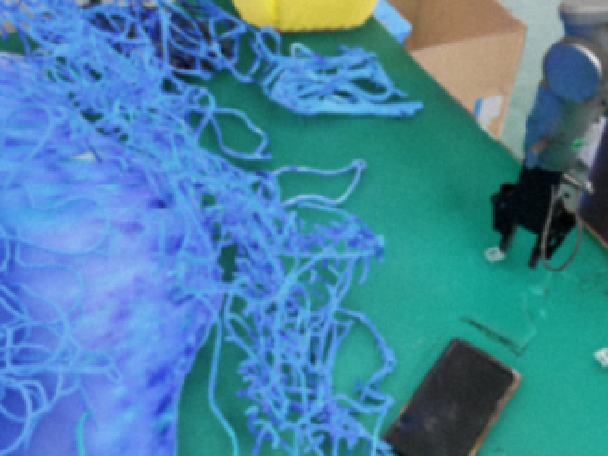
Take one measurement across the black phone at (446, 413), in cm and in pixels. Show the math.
Actual size ≈ 7.8 cm
Edges: (414, 393), (483, 437)
Size in the image = √((483 − 414)² + (437 − 393)²) = 82 px
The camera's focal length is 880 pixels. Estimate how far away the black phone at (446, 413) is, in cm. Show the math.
Depth = focal length × actual size ÷ size in the image = 880 × 7.8 ÷ 82 = 83.7 cm
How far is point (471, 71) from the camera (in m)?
2.01
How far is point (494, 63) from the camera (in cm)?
203.4
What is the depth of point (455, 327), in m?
0.94
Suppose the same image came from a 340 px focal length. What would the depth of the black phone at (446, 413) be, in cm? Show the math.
Depth = focal length × actual size ÷ size in the image = 340 × 7.8 ÷ 82 = 32.3 cm
